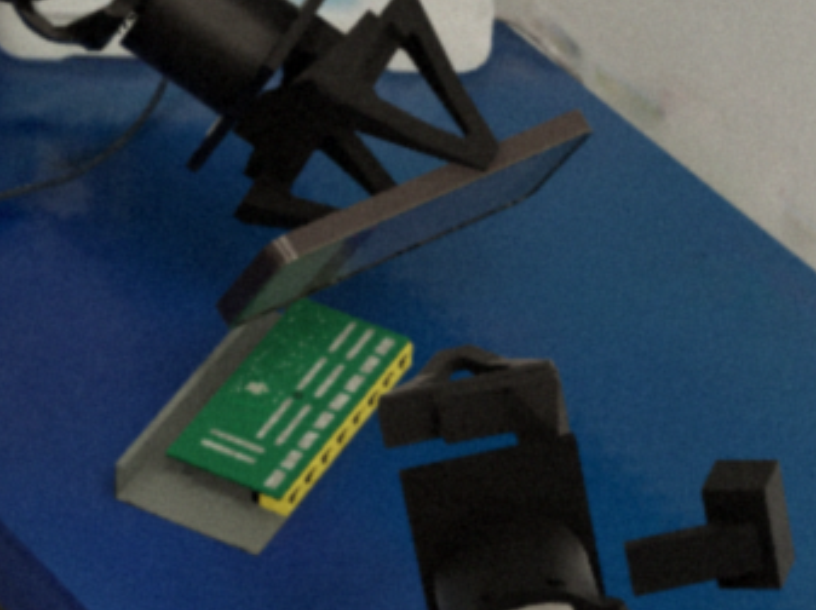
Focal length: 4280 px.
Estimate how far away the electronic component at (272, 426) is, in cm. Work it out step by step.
Real span: about 7.4 cm
Opposite edges: (198, 367), (326, 470)
Span in pixels = sqrt((326 - 198)^2 + (470 - 367)^2) = 164 px
Depth = focal length * real span / span in pixels = 4280 * 7.4 / 164 = 193.1 cm
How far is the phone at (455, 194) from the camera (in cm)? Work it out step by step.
Real span: about 17.7 cm
Opposite edges: (220, 298), (593, 134)
Span in pixels = sqrt((593 - 220)^2 + (298 - 134)^2) = 407 px
Depth = focal length * real span / span in pixels = 4280 * 17.7 / 407 = 186.1 cm
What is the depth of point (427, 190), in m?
1.771
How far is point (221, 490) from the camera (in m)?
1.818
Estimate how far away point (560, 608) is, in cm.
144.7
